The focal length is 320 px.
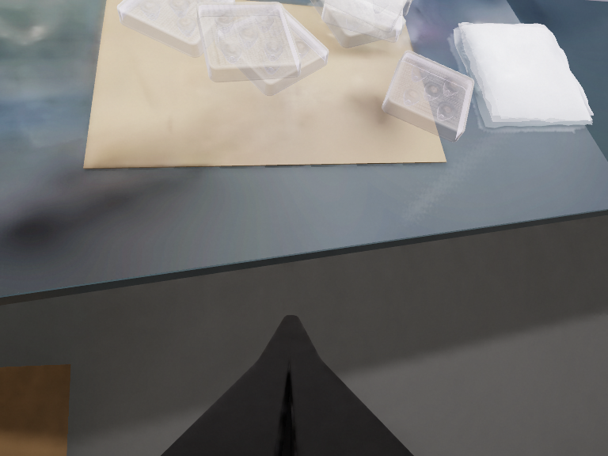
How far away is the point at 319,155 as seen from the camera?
355 mm

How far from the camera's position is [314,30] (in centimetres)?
42.8

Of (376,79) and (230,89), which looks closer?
(230,89)

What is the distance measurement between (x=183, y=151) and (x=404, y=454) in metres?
0.333

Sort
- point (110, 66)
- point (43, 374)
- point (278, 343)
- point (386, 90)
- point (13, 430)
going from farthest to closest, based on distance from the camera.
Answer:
point (43, 374)
point (13, 430)
point (386, 90)
point (110, 66)
point (278, 343)

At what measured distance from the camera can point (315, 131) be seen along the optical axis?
0.366 m

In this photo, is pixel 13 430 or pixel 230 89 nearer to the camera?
pixel 230 89

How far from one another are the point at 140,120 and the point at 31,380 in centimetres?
71.2

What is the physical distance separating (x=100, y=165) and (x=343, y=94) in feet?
0.913

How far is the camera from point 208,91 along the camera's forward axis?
0.360 metres

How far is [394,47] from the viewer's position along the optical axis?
44.4 cm

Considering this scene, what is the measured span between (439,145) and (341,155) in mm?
128

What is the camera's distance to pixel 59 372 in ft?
2.650

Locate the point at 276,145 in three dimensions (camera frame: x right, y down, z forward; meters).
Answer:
(-0.030, -0.090, 0.350)

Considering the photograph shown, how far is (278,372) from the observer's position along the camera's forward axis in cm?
7.0

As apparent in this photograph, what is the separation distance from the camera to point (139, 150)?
12.61 inches

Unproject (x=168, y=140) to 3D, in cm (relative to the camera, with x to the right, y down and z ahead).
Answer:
(-13.9, -9.0, 33.0)
